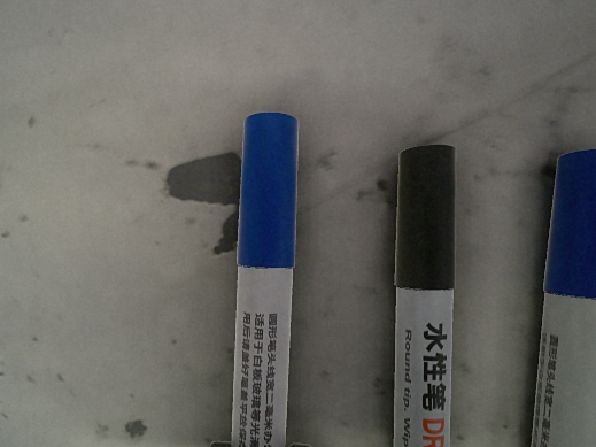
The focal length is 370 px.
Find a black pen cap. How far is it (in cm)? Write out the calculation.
Position in the image: (432, 208)
Edges: (425, 145), (425, 289)
Size in the image = 289 - 145 = 144 px
Physical size ≈ 3.4 cm
Depth = focal length × physical size / size in the image = 370 × 3.4 / 144 = 8.7 cm
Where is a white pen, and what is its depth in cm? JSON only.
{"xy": [426, 395], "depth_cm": 8.8}
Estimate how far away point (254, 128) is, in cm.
8.1
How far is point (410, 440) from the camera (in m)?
0.091
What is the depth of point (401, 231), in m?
0.091
